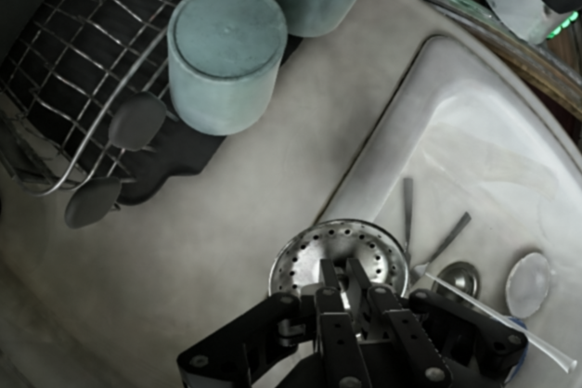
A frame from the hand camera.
[INFO] end effector tip to the fork at 409,200 distance (centimeters): 33.2
